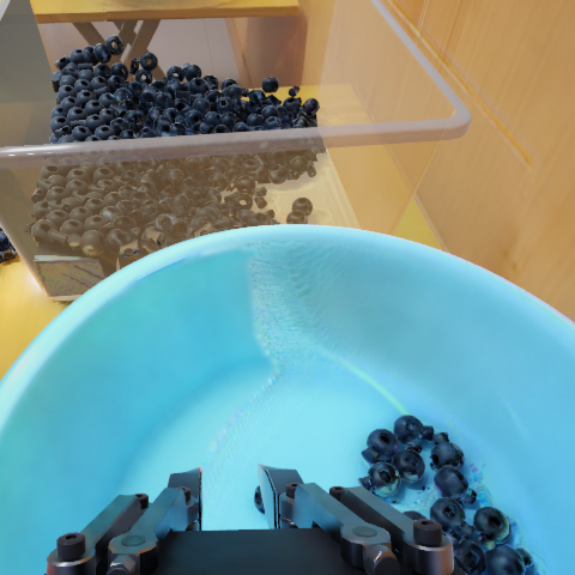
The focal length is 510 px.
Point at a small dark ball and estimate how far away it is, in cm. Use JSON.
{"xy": [449, 485], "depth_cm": 27.5}
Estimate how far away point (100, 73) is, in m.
0.493
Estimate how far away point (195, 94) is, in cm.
50.7
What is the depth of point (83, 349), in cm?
26.1
